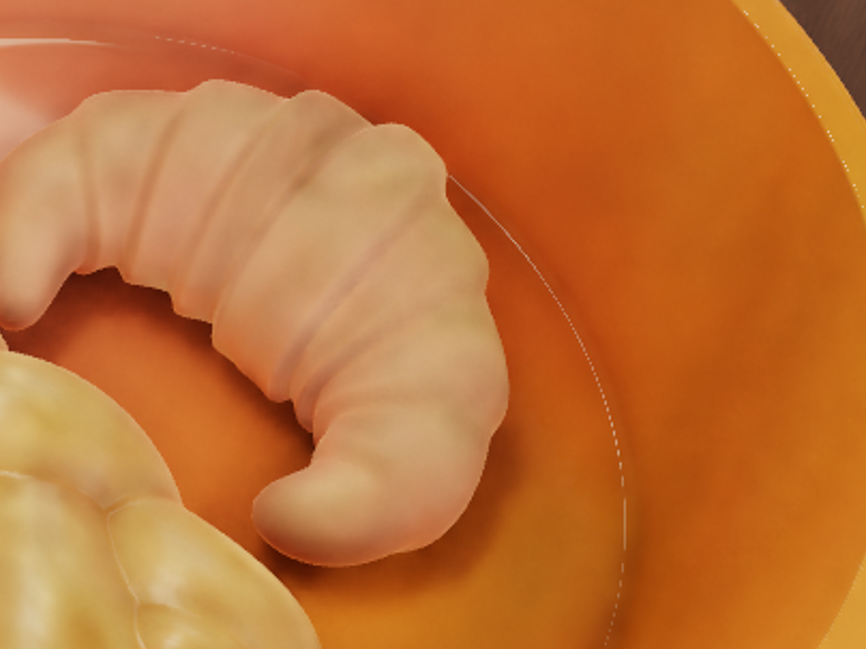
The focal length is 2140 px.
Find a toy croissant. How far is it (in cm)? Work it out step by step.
Location: (290, 273)
Opposite edges: (68, 115), (486, 455)
Apparent size = √((486 - 68)² + (455 - 115)²) = 539 px
Real size ≈ 6.0 cm
Distance from the camera = focal length · real size / apparent size = 2140 · 6.0 / 539 = 23.8 cm
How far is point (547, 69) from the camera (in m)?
0.263
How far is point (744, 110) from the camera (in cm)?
24.5
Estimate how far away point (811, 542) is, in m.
0.217
